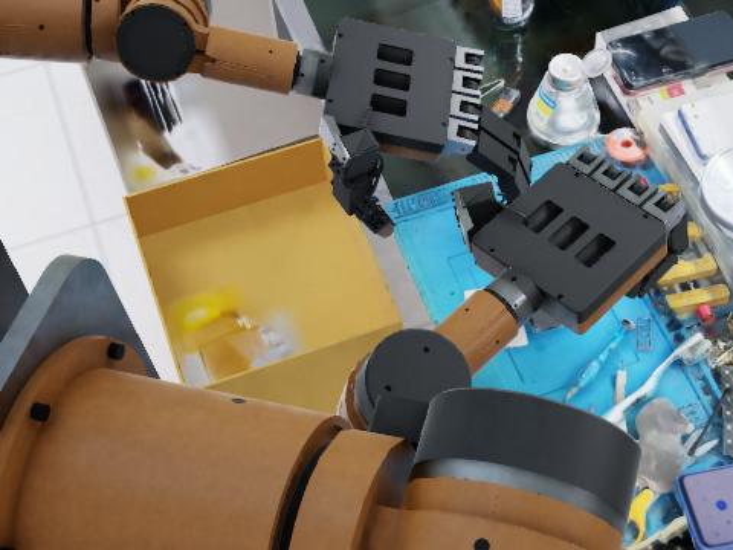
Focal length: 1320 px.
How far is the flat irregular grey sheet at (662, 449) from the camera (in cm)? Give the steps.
True size ≈ 9.7 cm
Opposite edges: (662, 397), (662, 494)
Size in pixels = 494 − 397 = 97 px
Distance from the camera = focal length × true size / size in pixels = 1320 × 9.7 / 97 = 132.0 cm
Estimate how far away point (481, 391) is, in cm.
69.5
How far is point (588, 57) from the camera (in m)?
1.419
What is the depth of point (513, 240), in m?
1.130
